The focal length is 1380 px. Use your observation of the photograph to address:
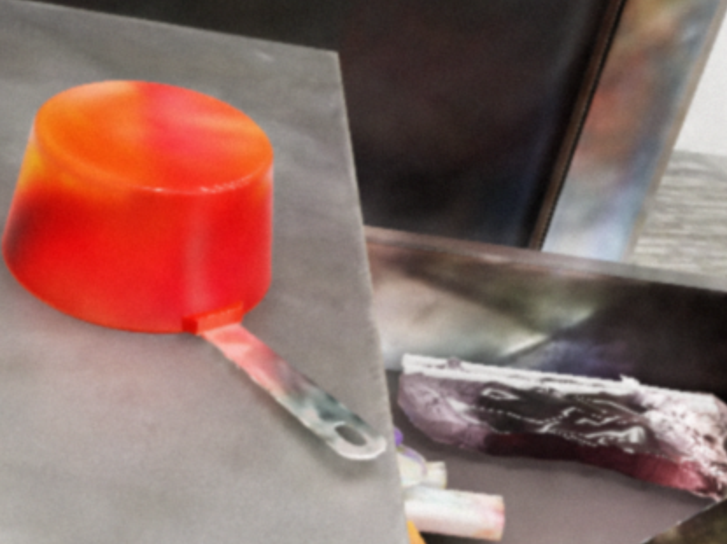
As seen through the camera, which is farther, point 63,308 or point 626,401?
point 626,401

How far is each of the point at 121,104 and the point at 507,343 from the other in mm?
285

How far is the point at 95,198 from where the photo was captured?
410 millimetres

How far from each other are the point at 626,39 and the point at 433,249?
0.438ft

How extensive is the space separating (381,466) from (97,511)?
8.6 centimetres

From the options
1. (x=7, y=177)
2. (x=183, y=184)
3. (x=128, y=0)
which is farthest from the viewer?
(x=128, y=0)

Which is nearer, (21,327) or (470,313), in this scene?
(21,327)

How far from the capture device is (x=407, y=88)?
0.652 m

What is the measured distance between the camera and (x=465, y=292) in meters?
0.655

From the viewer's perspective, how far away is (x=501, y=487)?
62.2 cm

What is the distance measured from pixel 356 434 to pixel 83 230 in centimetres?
10.3

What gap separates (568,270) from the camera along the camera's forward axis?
0.652 metres

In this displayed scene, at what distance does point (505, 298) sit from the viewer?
659 millimetres

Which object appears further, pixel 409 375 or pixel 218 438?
pixel 409 375

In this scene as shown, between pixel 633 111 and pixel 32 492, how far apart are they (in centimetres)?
40.1

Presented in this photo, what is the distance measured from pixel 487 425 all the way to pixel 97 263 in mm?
259

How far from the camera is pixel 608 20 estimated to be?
643mm

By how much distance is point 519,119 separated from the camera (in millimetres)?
665

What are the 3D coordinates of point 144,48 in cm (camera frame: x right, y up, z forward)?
(-9.5, 9.7, 59.7)

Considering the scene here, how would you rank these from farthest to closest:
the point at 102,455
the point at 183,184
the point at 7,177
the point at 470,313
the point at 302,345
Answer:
the point at 470,313 > the point at 7,177 > the point at 302,345 > the point at 183,184 > the point at 102,455

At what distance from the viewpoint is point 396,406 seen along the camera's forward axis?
654mm

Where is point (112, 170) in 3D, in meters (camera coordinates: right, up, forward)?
(-0.075, 0.030, 0.411)

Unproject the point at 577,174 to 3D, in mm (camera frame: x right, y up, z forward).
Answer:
(106, 49, 689)
